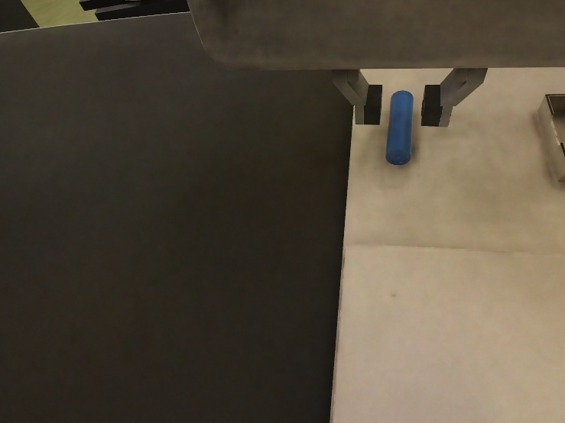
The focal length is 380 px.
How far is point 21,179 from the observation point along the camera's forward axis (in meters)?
0.290

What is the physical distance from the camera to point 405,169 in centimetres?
22.3

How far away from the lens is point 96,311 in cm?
21.7

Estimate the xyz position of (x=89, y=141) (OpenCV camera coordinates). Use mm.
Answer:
(-149, -54, 300)

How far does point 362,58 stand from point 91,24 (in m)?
0.353

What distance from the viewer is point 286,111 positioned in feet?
0.915

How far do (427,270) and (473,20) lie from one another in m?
0.107

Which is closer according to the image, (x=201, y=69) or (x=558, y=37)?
(x=558, y=37)

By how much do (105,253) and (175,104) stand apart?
132 millimetres

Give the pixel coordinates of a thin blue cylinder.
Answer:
(402,127)

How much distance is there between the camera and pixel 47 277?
0.236 m

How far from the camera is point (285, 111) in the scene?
11.01 inches

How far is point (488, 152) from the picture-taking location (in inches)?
8.61

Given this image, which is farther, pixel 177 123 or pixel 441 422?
pixel 177 123

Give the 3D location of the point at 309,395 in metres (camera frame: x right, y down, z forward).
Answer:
(0.012, 0.083, 0.174)

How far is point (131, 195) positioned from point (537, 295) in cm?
23.6

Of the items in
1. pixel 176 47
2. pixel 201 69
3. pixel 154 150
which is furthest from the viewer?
pixel 176 47

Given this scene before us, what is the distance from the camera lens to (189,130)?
0.939ft
